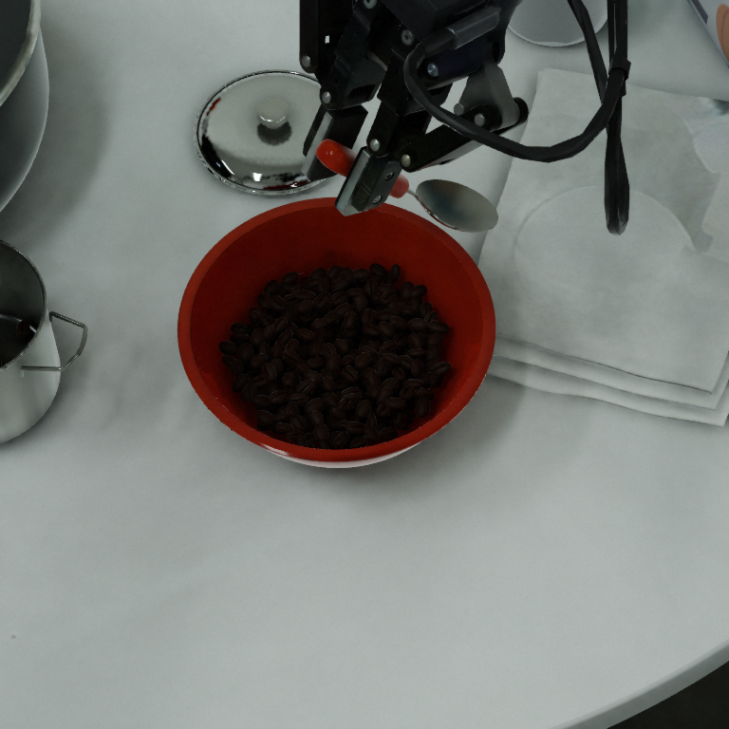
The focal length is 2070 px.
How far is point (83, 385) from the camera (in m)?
1.108
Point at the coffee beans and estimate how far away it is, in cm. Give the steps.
Location: (366, 340)
Edge pixels: (344, 335), (396, 353)
Apparent span = √((396 - 344)² + (353 - 335)²) = 55 px
Real span ≈ 3.0 cm
Distance from the camera = focal length × real span / apparent span = 2070 × 3.0 / 55 = 112.9 cm
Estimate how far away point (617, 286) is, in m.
1.128
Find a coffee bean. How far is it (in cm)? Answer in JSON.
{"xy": [308, 439], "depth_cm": 105.7}
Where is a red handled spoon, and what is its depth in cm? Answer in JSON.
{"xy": [471, 211], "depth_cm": 106.4}
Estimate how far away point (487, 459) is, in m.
1.081
